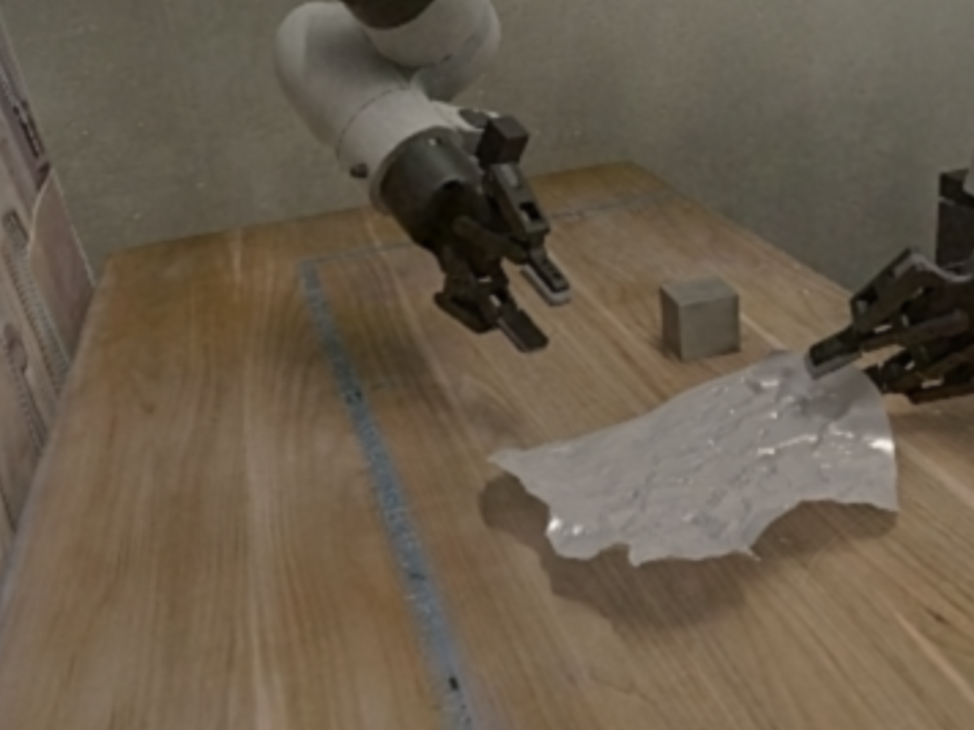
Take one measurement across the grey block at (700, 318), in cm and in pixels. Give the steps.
True span ≈ 7.2 cm
Edge pixels: (696, 278), (704, 357)
Span in pixels = √((704 − 696)² + (357 − 278)²) = 79 px
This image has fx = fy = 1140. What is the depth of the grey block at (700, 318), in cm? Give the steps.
Distance from the camera = focal length × true span ÷ span in pixels = 1140 × 7.2 ÷ 79 = 103.9 cm
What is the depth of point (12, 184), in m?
1.216
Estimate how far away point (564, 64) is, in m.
1.553
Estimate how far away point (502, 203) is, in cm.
80.2
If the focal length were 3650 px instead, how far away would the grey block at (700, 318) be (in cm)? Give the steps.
Distance from the camera = focal length × true span ÷ span in pixels = 3650 × 7.2 ÷ 79 = 332.7 cm
